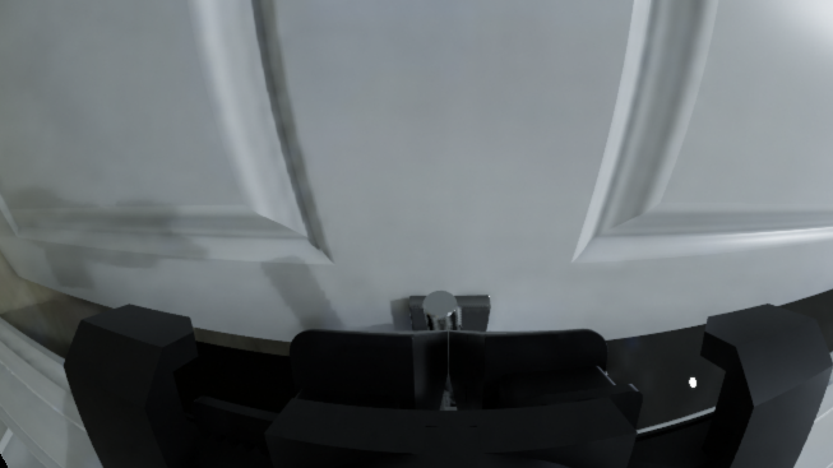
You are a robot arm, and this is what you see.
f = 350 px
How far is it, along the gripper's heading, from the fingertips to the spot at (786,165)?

5.2cm

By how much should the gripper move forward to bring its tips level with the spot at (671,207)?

7.8cm

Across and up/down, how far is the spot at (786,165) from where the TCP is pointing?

right 27.6cm; up 9.0cm

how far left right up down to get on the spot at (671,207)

right 16.0cm; up 5.5cm

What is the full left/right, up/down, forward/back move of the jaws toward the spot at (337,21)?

left 5.3cm; up 14.3cm; forward 0.7cm

